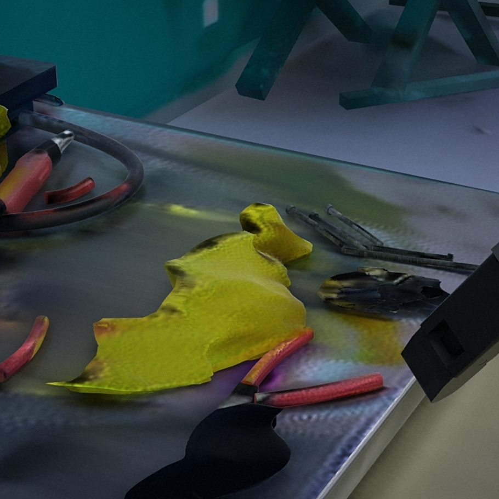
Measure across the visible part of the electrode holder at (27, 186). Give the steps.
True size ≈ 3.9 cm
Opposite edges: (19, 159), (47, 180)
Apparent size = √((47 − 19)² + (180 − 159)²) = 35 px
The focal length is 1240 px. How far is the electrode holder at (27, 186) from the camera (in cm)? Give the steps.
Distance = focal length × true size ÷ apparent size = 1240 × 3.9 ÷ 35 = 138.2 cm
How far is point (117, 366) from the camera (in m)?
1.032
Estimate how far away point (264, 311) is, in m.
1.090
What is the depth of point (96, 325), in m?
1.078
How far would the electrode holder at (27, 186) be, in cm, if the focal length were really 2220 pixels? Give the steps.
Distance = focal length × true size ÷ apparent size = 2220 × 3.9 ÷ 35 = 247.4 cm
